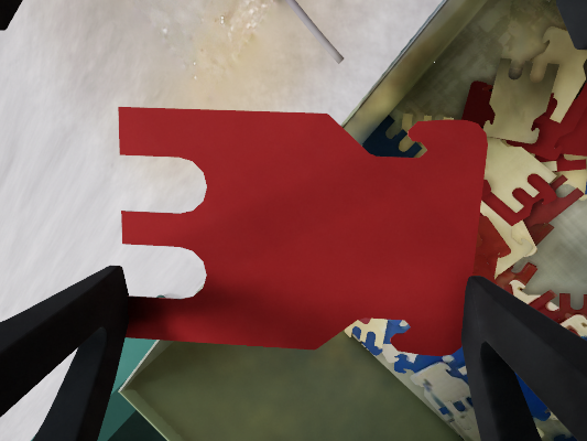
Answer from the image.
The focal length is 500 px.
What's the camera depth reading for the cream plate @ (x=576, y=174), in inches? Number only. 21.5
So how far away from us is point (x=267, y=15) in this picture, in inches? Number only. 25.9
Has point (x=80, y=411) got more than 8 in of space between it and the camera? Answer yes or no. no
Which lies at a shorter distance from the camera: point (x=243, y=237) or point (x=526, y=394)? point (x=243, y=237)
